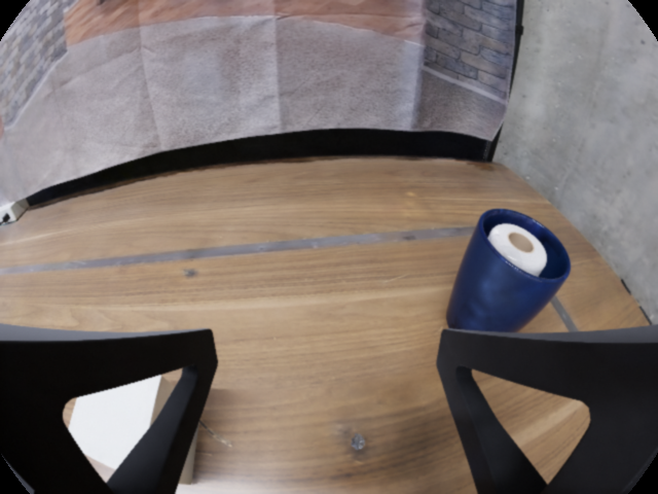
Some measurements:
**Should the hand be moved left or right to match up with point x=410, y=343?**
right

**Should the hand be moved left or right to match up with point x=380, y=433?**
right

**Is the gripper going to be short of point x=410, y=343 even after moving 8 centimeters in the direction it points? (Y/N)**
Y

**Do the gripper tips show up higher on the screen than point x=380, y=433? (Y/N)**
Y

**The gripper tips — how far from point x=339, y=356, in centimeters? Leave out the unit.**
13.7

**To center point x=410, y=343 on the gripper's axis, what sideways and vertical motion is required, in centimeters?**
right by 7.2, down by 6.9

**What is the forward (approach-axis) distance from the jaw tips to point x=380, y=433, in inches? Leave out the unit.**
2.4

